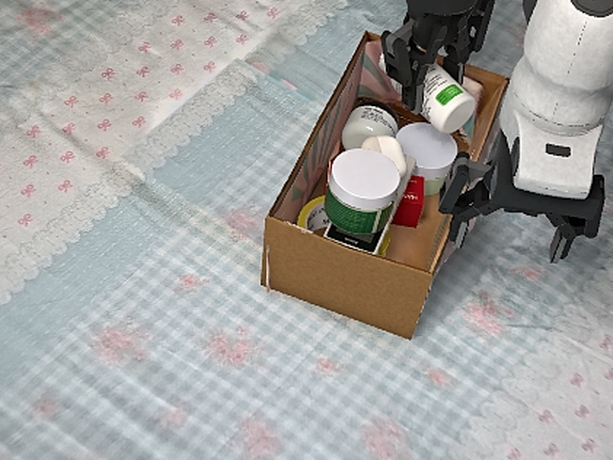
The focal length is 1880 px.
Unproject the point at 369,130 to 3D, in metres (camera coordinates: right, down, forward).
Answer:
(0.065, -0.103, 1.944)

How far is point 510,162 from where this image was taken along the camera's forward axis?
1.627 m

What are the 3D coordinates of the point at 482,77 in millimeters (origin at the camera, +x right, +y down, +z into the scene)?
(185, -160, 1970)

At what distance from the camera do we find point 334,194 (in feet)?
5.938

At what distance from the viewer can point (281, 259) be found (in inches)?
71.50

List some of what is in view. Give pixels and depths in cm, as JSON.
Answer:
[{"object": "white pill bottle", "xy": [455, 106], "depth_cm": 187.0}, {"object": "green jar", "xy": [364, 226], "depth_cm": 181.9}]

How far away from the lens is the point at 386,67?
185.3cm

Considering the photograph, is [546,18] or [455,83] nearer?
[546,18]

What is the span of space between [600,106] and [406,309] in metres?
0.336

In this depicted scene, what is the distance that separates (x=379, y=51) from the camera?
1990 mm

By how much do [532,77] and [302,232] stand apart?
31.9cm

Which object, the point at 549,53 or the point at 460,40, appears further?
the point at 460,40

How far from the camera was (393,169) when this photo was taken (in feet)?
5.973

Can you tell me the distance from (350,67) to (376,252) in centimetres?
22.5

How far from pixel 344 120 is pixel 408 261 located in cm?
18.9

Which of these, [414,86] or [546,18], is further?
[414,86]

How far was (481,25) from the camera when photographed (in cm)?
188.6

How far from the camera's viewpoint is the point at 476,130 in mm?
2013
